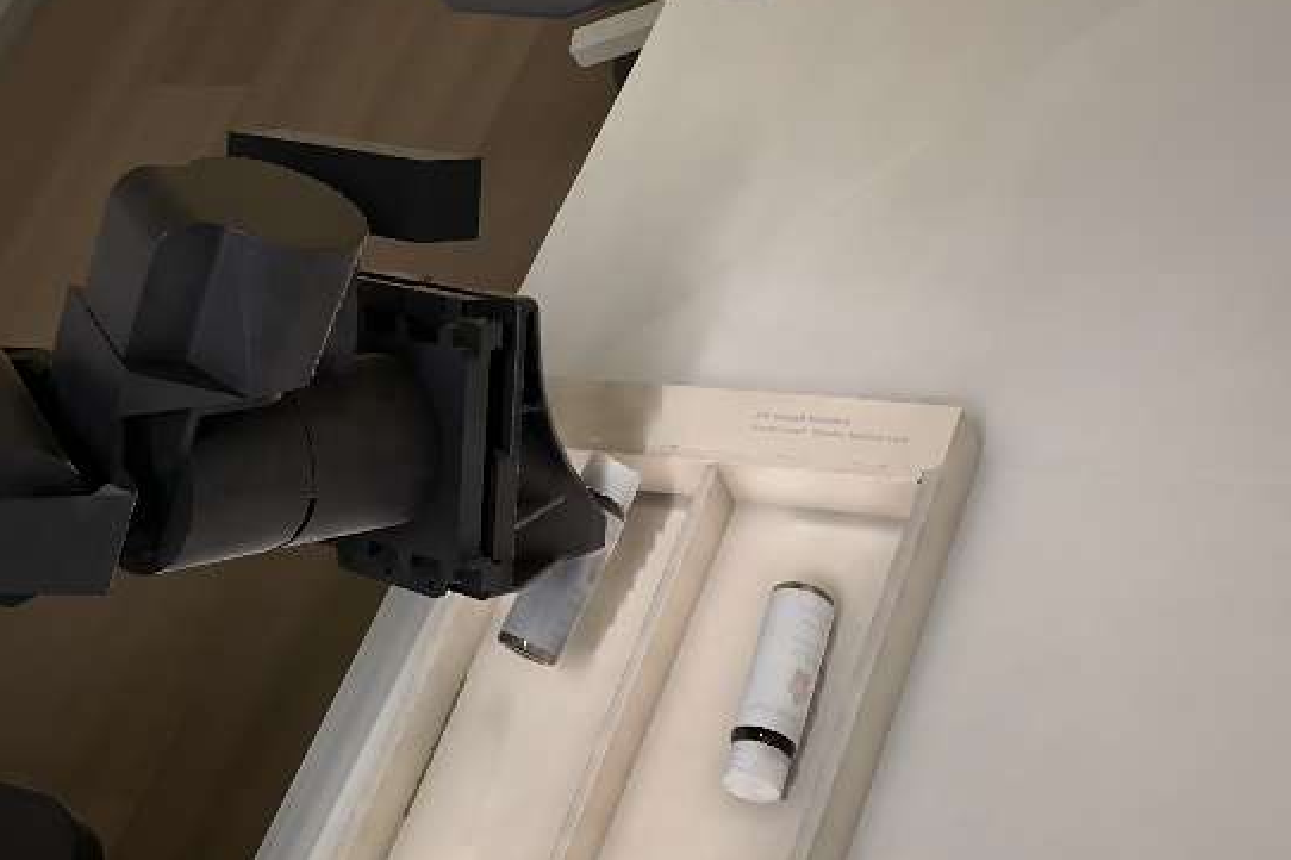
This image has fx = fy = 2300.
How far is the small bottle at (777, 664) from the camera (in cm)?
80.2
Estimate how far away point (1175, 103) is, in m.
0.910
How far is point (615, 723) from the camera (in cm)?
82.2
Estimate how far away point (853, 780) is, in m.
0.781
